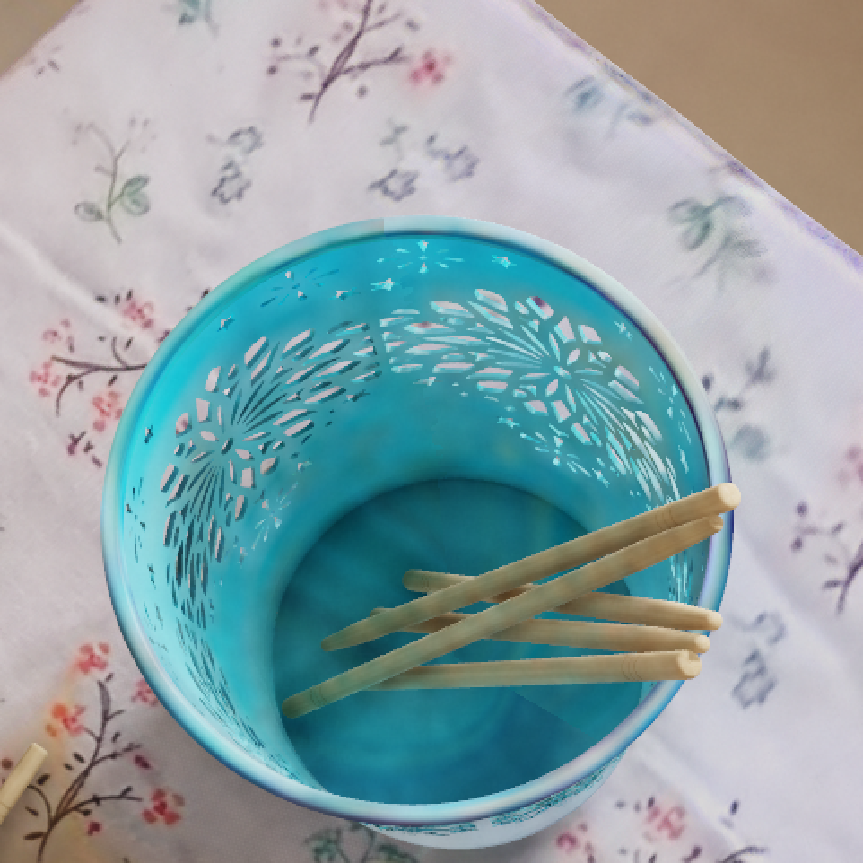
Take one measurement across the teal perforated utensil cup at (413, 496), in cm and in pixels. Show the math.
True span ~ 13.1 cm
Edge pixels: (338, 817), (478, 220)
Span in the image = sqrt((478 - 338)**2 + (817 - 220)**2) = 613 px
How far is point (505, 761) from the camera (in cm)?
66.4
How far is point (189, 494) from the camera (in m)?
0.593
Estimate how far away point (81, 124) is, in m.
0.742
